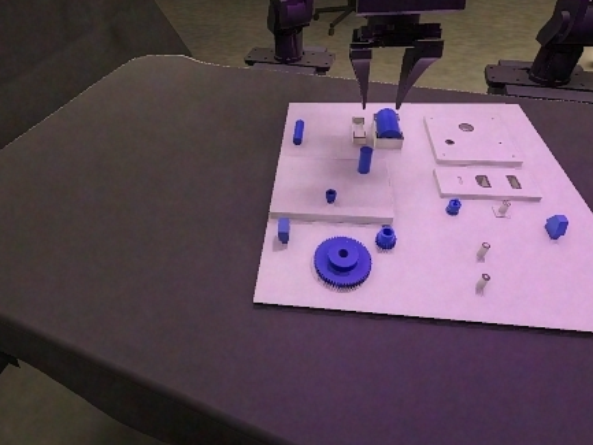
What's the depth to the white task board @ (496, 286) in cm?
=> 37.2
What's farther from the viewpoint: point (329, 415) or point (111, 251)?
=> point (111, 251)
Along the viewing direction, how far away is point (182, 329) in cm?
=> 35.5
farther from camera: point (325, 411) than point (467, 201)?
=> no
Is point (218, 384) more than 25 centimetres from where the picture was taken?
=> yes
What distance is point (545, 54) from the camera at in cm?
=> 58.8
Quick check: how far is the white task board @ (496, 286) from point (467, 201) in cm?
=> 11.6
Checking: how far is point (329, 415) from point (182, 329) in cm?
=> 15.9
